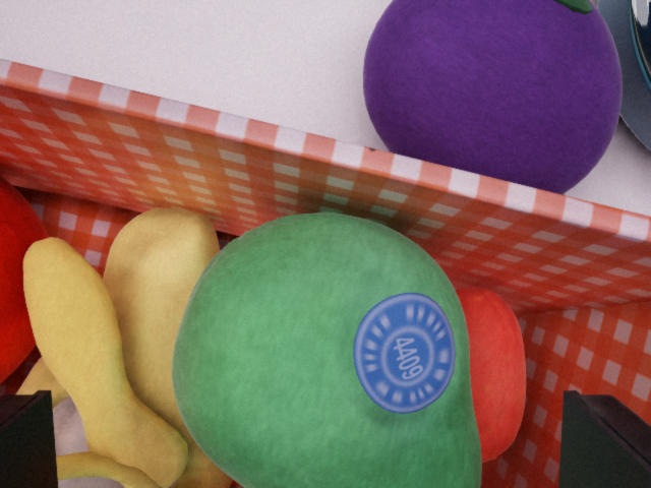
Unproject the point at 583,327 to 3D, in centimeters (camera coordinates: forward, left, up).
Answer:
(16.2, -7.0, -2.3)

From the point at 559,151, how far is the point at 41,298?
133 millimetres

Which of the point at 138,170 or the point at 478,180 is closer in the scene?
the point at 478,180

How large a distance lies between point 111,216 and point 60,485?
8.9cm

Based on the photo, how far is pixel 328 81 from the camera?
0.204m

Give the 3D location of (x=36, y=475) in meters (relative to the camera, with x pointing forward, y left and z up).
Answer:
(0.085, 0.041, -0.033)

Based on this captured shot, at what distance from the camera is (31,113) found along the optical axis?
0.116 metres

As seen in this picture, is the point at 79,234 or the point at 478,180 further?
the point at 79,234

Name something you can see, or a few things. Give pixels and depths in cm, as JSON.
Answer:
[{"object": "green plush toy", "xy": [387, 364], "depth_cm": 11.0}]

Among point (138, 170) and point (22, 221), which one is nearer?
point (138, 170)

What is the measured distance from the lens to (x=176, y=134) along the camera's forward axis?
0.109m

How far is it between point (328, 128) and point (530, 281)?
0.089 m

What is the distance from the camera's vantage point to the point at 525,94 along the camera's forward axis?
0.146 metres

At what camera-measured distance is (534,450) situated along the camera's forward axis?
0.170m

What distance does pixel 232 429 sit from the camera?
0.106m

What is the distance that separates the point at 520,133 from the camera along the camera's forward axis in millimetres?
151

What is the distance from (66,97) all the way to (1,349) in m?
0.085

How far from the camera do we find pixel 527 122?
14.9 centimetres
